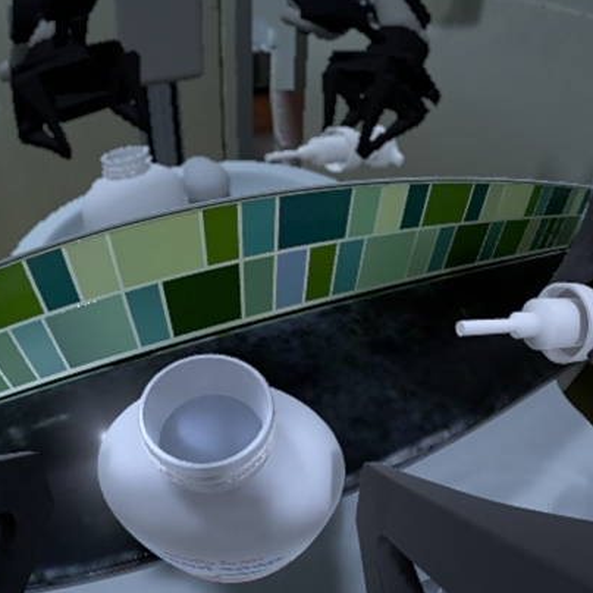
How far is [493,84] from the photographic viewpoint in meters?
0.20

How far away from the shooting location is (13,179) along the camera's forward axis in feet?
0.41

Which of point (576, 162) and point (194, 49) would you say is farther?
point (576, 162)

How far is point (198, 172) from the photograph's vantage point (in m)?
0.17

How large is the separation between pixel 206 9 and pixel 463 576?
7.19 inches

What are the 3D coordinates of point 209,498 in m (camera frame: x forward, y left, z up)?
(0.084, 0.022, -0.051)

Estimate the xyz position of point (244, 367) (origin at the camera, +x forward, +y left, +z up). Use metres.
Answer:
(0.099, 0.014, -0.019)

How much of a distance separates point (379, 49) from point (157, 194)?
0.13 metres

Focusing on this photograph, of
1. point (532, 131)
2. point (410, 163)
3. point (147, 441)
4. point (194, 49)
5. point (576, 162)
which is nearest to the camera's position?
point (147, 441)

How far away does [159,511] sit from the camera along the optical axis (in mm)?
83

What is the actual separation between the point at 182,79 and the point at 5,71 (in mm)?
74

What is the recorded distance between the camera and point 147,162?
0.15 meters

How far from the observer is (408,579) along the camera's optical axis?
4.6 centimetres

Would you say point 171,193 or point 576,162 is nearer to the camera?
point 171,193

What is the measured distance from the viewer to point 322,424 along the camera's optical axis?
0.11m

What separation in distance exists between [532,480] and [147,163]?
1.166 ft

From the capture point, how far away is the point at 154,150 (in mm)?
151
